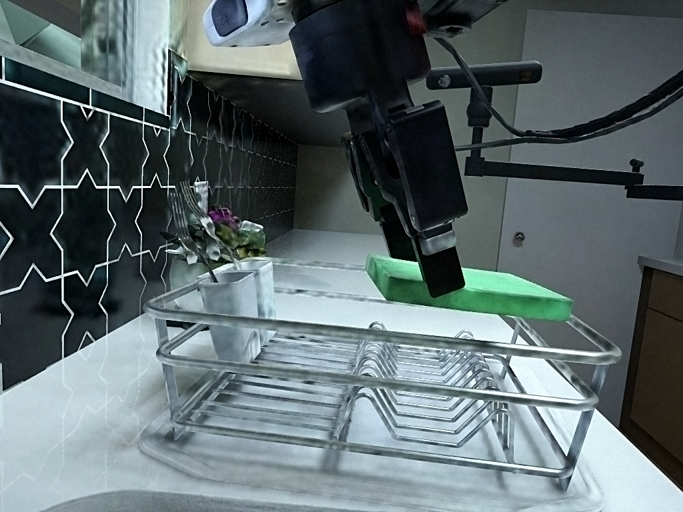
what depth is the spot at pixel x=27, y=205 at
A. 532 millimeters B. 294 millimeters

A

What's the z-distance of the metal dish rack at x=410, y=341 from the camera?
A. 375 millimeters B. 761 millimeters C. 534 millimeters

A

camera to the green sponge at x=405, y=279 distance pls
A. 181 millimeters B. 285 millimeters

B

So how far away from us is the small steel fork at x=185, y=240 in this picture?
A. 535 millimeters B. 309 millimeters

A

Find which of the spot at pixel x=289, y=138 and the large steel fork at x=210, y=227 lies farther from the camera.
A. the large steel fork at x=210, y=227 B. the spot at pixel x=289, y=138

B

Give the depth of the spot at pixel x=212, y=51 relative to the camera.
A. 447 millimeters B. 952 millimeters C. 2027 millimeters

B

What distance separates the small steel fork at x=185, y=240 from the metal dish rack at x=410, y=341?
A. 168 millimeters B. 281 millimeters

B

